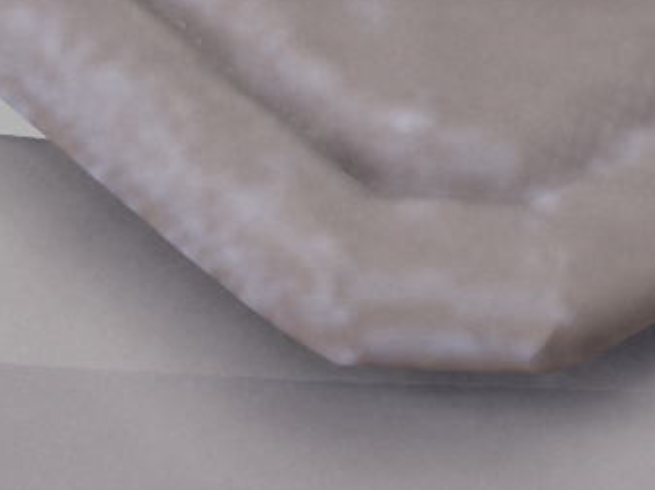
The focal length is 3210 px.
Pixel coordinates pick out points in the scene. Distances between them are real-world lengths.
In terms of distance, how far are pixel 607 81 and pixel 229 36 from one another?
0.138ft

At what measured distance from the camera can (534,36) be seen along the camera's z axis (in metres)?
0.353

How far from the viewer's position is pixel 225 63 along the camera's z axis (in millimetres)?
354

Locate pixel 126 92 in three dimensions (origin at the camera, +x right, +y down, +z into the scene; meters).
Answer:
(-0.022, -0.016, 0.345)

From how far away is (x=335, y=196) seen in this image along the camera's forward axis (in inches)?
13.12

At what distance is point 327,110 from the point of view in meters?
0.347

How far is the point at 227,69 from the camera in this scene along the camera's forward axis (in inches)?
13.88

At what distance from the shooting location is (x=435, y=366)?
32.7 centimetres

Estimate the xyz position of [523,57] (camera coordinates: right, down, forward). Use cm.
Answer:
(2.1, -2.0, 35.1)

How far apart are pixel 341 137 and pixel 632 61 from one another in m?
0.033

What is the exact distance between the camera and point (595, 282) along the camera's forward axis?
32.7cm

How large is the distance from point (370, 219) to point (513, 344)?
2.0cm

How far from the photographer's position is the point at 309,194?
0.333m

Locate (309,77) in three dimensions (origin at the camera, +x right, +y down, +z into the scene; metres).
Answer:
(-0.002, -0.018, 0.349)

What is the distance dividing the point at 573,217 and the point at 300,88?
0.036 metres

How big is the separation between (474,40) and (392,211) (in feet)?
0.095

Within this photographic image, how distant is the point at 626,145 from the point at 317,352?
1.66 inches

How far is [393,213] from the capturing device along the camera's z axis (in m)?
0.332
